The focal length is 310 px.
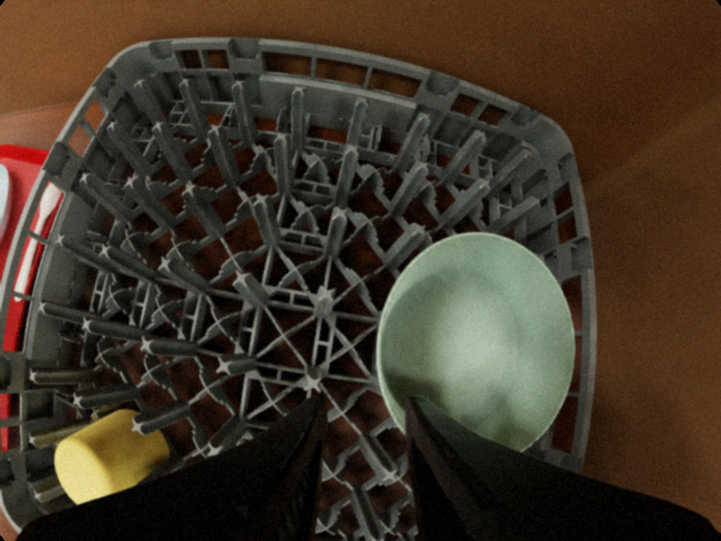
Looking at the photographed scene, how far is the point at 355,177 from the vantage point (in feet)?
1.015

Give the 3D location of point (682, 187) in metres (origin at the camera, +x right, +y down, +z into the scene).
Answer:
(0.346, -0.089, 0.191)

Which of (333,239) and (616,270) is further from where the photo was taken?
(616,270)

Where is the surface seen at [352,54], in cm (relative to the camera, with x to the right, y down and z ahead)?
(-0.7, -19.1, 22.7)

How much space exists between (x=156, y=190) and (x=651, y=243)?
526 millimetres

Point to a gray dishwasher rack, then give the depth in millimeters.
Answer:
(131, 76), 225 millimeters

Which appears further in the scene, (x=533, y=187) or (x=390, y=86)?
(x=533, y=187)

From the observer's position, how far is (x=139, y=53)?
206mm

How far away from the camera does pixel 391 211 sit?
0.277 meters

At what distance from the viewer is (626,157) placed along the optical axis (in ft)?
0.902

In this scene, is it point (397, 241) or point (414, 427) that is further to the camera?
point (397, 241)

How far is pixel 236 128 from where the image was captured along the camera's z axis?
0.921 feet

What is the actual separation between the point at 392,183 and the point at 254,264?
0.534 feet

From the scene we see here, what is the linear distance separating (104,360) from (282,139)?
0.759ft

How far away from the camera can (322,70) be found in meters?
0.270

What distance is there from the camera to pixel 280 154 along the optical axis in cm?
21.6

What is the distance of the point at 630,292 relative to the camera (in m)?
0.262

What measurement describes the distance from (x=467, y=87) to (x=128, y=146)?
1.045 feet
